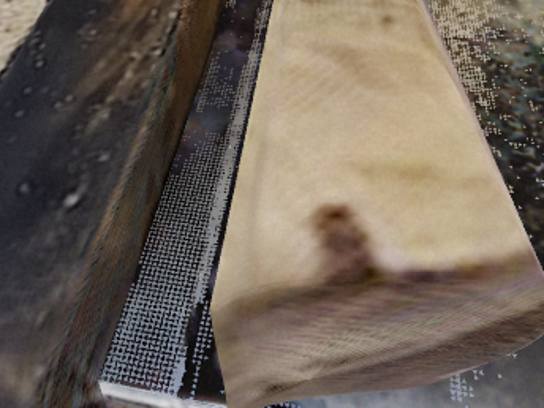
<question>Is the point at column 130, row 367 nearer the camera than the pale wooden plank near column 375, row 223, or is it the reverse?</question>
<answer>The pale wooden plank near column 375, row 223, by the look of it.</answer>
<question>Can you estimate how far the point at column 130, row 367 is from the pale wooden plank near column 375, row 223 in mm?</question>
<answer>~129 millimetres</answer>
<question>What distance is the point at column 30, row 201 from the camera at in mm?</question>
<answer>It's roughly 165 millimetres from the lens.</answer>
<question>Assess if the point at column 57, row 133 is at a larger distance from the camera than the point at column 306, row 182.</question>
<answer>yes</answer>
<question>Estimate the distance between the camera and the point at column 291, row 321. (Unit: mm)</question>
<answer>102 millimetres or so.</answer>
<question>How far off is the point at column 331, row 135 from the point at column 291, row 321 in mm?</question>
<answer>approx 42 millimetres</answer>
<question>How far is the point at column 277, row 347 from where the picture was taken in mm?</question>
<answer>I'd say 116 millimetres.</answer>
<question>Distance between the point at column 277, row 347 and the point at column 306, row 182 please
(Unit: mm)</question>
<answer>Around 44 millimetres.</answer>
